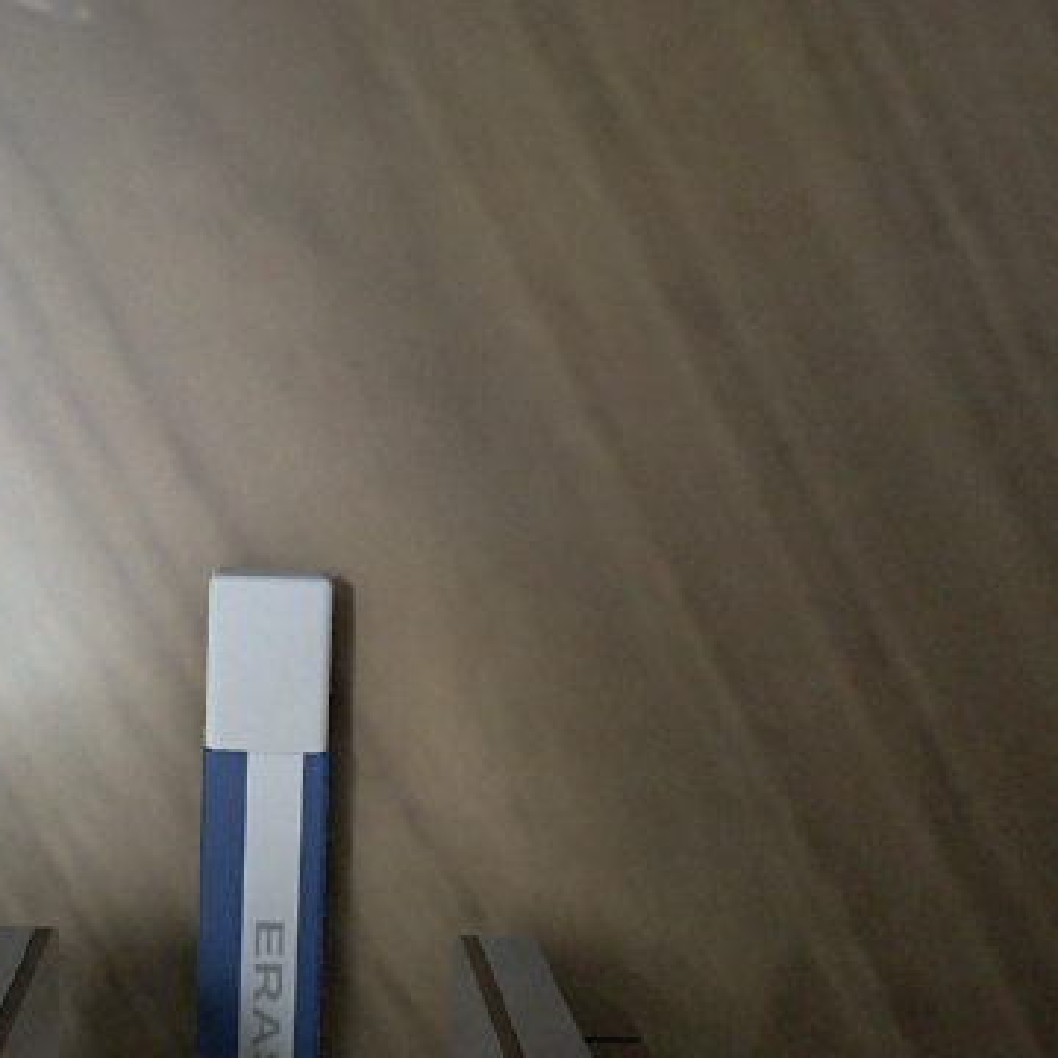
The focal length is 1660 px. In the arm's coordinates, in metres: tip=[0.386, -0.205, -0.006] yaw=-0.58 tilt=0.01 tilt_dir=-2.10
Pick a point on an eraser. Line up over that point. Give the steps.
Eraser: pixel (286, 630)
Going straight down, the gripper lands at: (256, 984)
Gap right in the picture: about 0.002 m
Gap up in the picture: about 0.036 m
Picture right, in the arm's axes = (cos(yaw), sin(yaw)) = (cos(-0.58), sin(-0.58)) = (0.836, -0.548)
Picture up, in the arm's axes = (-sin(yaw), cos(yaw)) = (0.548, 0.836)
Move = gap right * picture right + gap up * picture up = 0.002 * (0.836, -0.548) + 0.036 * (0.548, 0.836) = (0.021, 0.029) m
Goal = tip + move = (0.386, -0.205) + (0.021, 0.029) = (0.407, -0.176) m
Distance to move = sqrt(0.021^2 + 0.029^2) = 0.036 m
Lined up before moving (within 0.02 m)? 0.036 >= 0.02, so no
